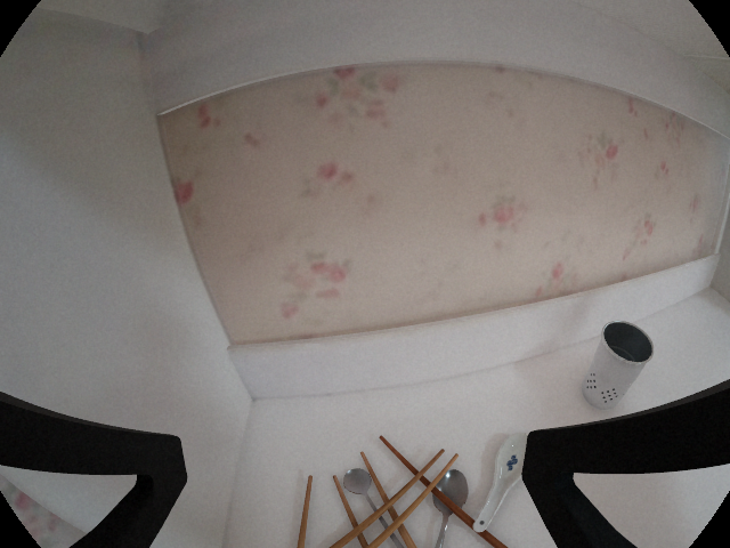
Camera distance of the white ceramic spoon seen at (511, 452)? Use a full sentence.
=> The white ceramic spoon seen at (511, 452) is at a depth of 10.6 inches.
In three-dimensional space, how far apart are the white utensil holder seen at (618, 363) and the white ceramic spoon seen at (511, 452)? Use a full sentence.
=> The white utensil holder seen at (618, 363) and the white ceramic spoon seen at (511, 452) sit about 6.6 inches from each other.
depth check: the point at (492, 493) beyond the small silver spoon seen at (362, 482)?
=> No
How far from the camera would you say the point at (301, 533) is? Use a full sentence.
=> The point at (301, 533) lies at roughly 8.2 inches from the camera.
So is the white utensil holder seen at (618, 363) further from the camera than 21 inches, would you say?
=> No
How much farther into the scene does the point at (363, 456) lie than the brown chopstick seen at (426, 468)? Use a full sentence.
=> The distance from the camera to the point at (363, 456) minus the distance to the brown chopstick seen at (426, 468) comes out to 1.7 inches.
